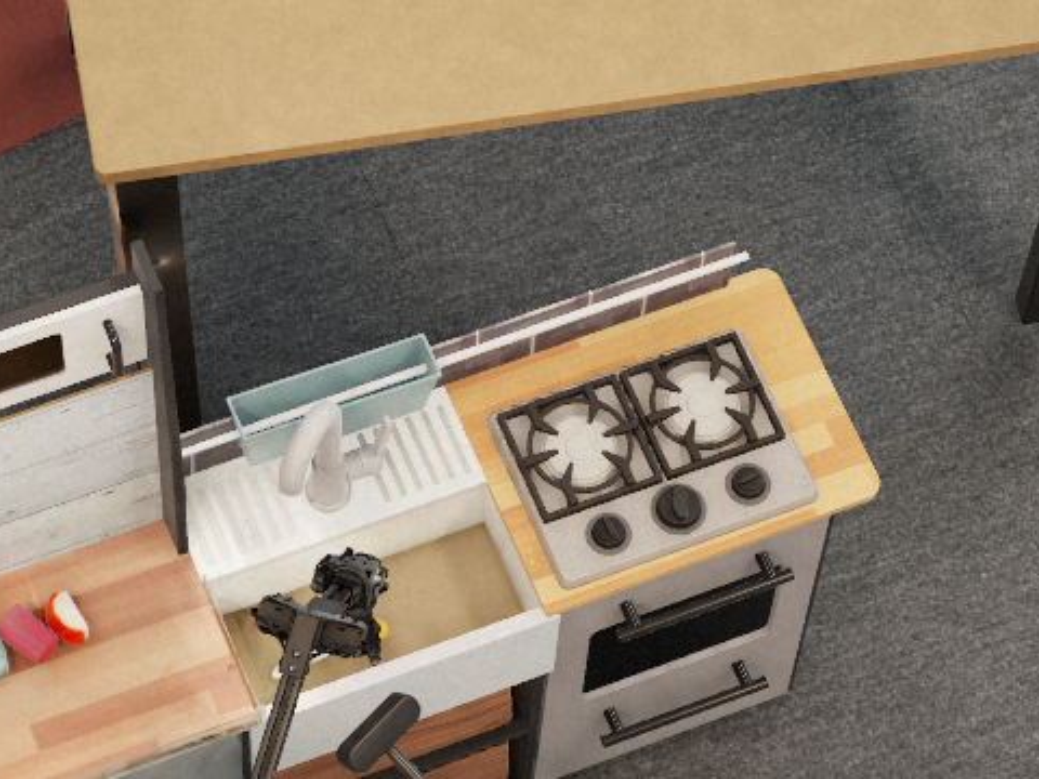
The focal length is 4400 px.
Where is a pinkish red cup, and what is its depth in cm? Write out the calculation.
Position in the image: (35, 645)
Edge pixels: (4, 616), (49, 653)
Size in pixels = √((49 - 4)² + (653 - 616)²) = 58 px
Real size ≈ 5.9 cm
Depth = focal length · real size / size in pixels = 4400 · 5.9 / 58 = 447.6 cm
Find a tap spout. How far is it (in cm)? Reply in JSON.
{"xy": [323, 423], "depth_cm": 435.7}
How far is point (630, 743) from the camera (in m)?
4.958
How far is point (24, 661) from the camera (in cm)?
447.3
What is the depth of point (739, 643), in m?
4.819
